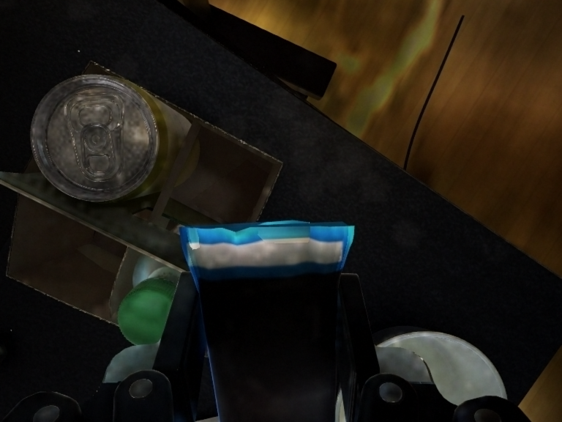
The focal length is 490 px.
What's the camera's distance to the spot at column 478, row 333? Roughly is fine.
Approximately 15in.
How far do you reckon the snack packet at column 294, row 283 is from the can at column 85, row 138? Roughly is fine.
Around 5in, point to point.
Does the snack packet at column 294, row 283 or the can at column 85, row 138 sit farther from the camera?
The can lies farther out.
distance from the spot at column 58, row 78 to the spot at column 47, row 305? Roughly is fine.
~7in
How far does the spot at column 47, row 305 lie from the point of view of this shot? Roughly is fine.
Around 14in.
